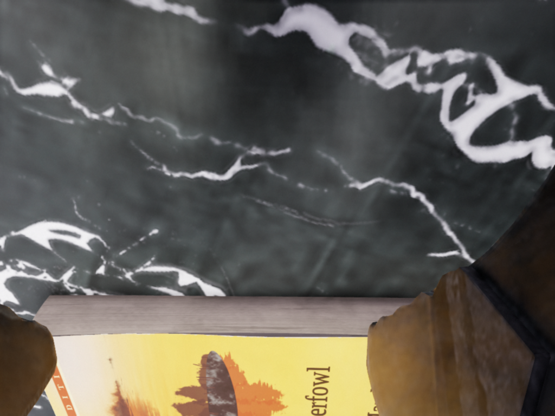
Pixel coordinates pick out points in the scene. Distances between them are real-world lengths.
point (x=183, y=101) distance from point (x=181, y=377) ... 10.5 centimeters
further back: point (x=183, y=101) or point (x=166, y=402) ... point (x=166, y=402)
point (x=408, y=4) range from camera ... 13.1 centimeters
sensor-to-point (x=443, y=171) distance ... 15.8 centimeters
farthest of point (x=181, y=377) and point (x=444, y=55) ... point (x=181, y=377)
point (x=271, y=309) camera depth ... 18.2 centimeters
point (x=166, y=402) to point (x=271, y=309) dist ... 5.9 centimeters
